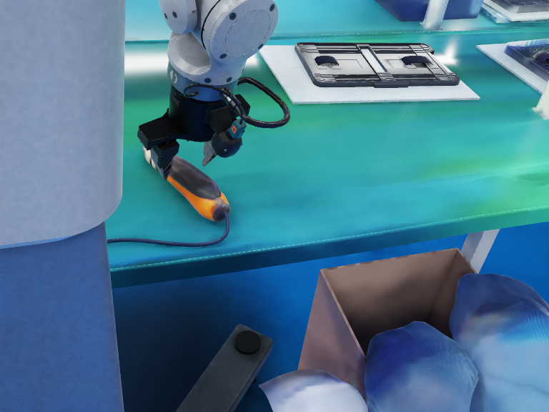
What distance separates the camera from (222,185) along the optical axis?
79.4 centimetres

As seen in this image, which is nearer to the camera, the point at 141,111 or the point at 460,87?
the point at 141,111

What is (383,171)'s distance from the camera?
860mm

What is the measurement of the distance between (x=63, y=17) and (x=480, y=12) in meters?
1.32

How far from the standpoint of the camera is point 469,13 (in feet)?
4.46

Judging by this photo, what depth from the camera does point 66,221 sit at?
0.38m

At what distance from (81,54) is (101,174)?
0.09 m

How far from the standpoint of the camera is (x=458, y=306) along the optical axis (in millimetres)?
1065

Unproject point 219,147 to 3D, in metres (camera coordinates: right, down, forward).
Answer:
(-0.060, -0.064, 0.643)

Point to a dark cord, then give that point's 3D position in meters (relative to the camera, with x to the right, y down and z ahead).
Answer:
[164,242], at (-0.130, 0.043, 0.692)

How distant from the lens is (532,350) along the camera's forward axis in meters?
0.93

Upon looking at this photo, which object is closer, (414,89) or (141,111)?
(141,111)

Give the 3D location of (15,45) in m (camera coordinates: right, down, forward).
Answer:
(-0.129, -0.080, 0.294)

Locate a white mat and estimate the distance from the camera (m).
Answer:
[289, 73], 1.058 m

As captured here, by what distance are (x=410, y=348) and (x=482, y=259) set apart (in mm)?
389

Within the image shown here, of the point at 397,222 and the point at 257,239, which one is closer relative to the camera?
the point at 257,239

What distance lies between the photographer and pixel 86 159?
355 mm

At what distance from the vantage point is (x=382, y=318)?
1330 millimetres

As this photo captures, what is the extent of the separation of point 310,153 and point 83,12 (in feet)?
1.96
